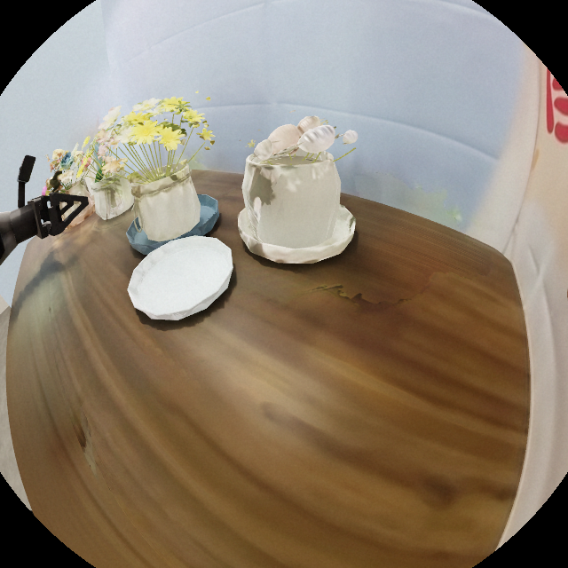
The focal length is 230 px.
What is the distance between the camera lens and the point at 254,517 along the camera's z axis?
0.269 feet

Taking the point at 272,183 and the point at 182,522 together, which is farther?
the point at 272,183

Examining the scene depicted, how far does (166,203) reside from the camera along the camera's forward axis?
0.246m

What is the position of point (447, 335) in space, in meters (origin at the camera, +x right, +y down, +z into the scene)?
(0.136, 0.043, 0.159)

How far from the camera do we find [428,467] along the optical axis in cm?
9.2

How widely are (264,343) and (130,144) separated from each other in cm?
22.7

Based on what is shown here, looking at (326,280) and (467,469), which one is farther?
(326,280)

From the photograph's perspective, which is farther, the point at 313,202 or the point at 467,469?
the point at 313,202

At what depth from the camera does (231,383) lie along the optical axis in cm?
14.5

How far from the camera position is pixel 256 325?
0.180m

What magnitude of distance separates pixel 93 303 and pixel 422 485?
33.2 centimetres

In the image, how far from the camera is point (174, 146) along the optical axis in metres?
0.193

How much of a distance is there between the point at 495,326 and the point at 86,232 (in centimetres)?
63.1

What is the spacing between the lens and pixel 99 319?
7.35 inches

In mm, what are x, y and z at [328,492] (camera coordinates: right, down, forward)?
(25, 115, 92)

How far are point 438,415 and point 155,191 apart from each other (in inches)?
13.29

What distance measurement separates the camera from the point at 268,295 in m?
0.202
